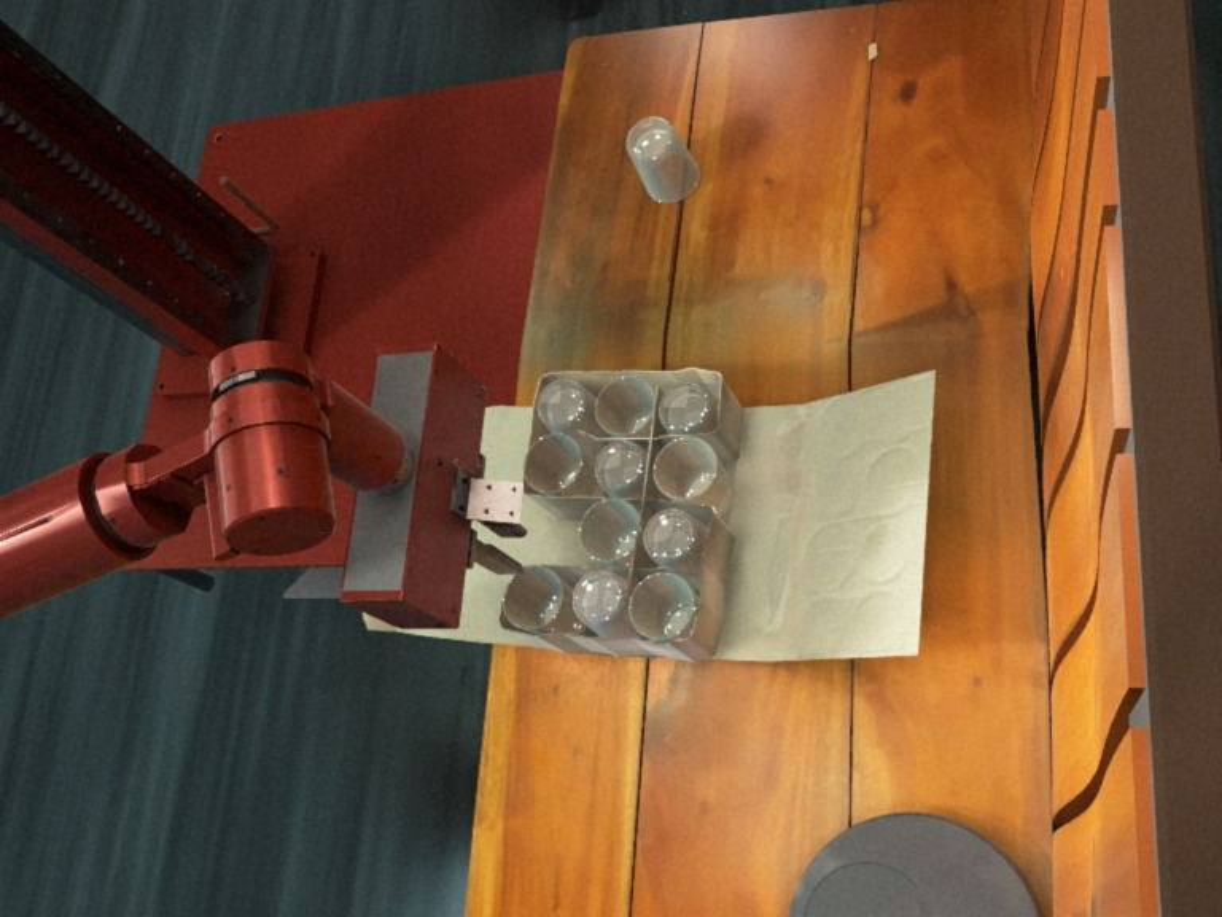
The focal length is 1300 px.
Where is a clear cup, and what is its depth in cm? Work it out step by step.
Position in the image: (662, 177)
Opposite edges: (643, 119), (683, 198)
Span in pixels = √((683 − 643)² + (198 − 119)²) = 89 px
True span ≈ 7.8 cm
Depth = focal length × true span ÷ span in pixels = 1300 × 7.8 ÷ 89 = 113.9 cm
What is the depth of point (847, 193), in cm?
107.4
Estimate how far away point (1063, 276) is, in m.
0.736
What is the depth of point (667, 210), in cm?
112.9
